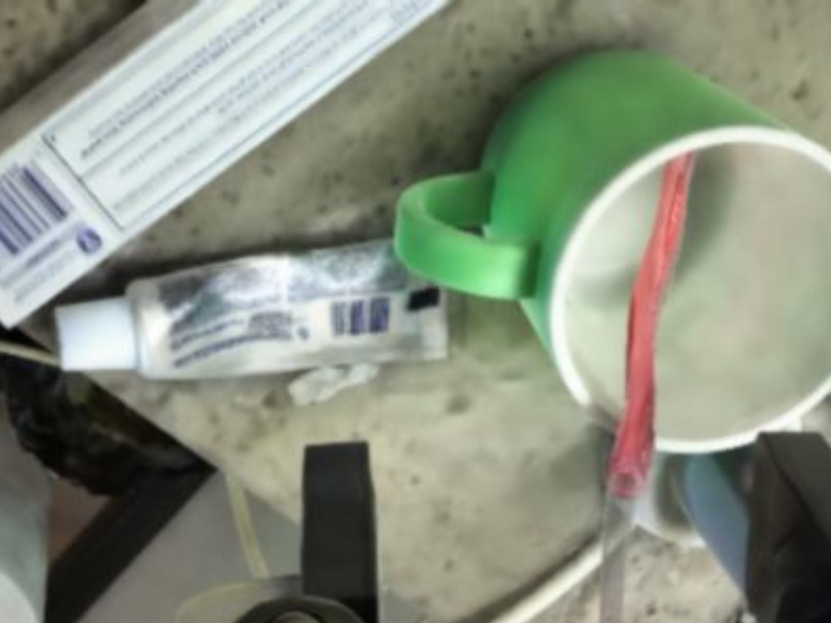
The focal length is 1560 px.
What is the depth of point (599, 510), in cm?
46.0
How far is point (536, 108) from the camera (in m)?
0.379
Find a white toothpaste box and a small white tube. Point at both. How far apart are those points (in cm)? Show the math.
White toothpaste box: at (99, 173), depth ≈ 35.8 cm
Small white tube: at (355, 290), depth ≈ 40.5 cm
Difference across the image ≈ 6.3 cm
Depth difference = 40.5 − 35.8 = 4.7 cm
Straight-line distance = √(difference across the image² + depth difference²) = √(6.3² + 4.7²) = 7.9 cm
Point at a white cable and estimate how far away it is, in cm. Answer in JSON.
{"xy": [594, 554], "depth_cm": 45.9}
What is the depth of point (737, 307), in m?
0.392
